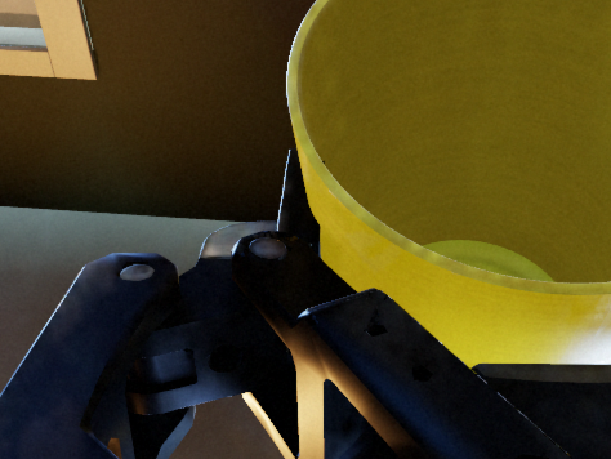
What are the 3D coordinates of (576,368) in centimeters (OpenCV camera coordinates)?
(3.3, 1.7, 10.0)

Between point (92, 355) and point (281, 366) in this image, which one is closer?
point (92, 355)

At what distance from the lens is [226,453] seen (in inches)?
64.41

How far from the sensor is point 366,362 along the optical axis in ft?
0.296

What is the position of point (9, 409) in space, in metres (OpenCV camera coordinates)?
(-0.032, 0.020, 0.092)

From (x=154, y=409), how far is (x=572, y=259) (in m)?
0.111

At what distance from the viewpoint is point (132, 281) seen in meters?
0.114

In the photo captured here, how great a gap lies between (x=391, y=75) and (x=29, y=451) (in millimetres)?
104

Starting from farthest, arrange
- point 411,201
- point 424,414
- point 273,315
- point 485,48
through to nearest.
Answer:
1. point 411,201
2. point 485,48
3. point 273,315
4. point 424,414

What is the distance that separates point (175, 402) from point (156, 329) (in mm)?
13

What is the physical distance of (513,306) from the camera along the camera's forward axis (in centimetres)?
10.8

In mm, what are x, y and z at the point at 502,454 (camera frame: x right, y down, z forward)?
(18, 21, 77)

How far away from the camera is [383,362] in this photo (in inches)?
3.54

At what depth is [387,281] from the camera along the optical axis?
11.9 centimetres

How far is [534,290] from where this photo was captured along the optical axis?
0.103m

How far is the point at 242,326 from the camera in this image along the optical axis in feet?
0.390

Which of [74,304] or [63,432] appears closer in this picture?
[63,432]

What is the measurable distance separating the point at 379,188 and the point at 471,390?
0.331ft

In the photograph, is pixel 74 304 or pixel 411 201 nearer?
pixel 74 304

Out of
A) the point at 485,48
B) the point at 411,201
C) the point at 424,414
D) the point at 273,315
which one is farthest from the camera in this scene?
the point at 411,201

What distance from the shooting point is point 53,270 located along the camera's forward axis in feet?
6.642

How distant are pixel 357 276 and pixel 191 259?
1.928 meters

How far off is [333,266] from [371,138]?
0.043 meters
